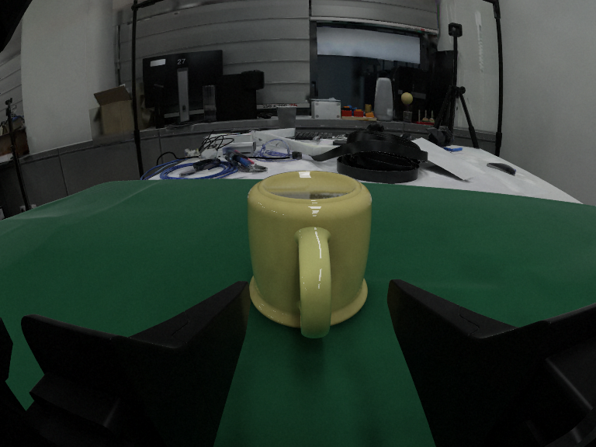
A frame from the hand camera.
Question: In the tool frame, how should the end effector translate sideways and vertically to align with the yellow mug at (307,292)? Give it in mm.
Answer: left by 4 mm; down by 14 mm

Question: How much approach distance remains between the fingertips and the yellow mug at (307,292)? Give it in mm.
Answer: about 25 mm

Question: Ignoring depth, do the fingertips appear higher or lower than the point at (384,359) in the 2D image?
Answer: higher

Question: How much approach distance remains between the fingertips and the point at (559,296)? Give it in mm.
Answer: about 61 mm

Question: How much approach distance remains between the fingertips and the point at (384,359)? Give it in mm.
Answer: about 32 mm

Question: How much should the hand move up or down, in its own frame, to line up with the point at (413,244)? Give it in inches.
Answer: down by 1.8 in

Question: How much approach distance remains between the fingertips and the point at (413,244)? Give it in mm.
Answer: about 174 mm

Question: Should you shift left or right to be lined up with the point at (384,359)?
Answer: right

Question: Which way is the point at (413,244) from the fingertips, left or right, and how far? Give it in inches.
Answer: right by 4.5 in

